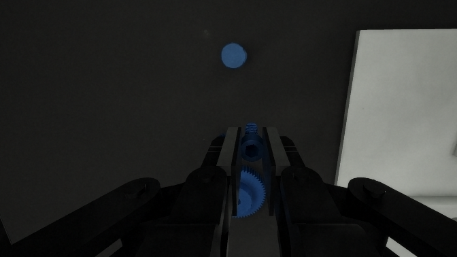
> The blue peg at pixel [235, 56]: how do the jaws need to move on all three axes to get there (cm)? No need to be exact.
left 1 cm, then up 4 cm, then forward 4 cm
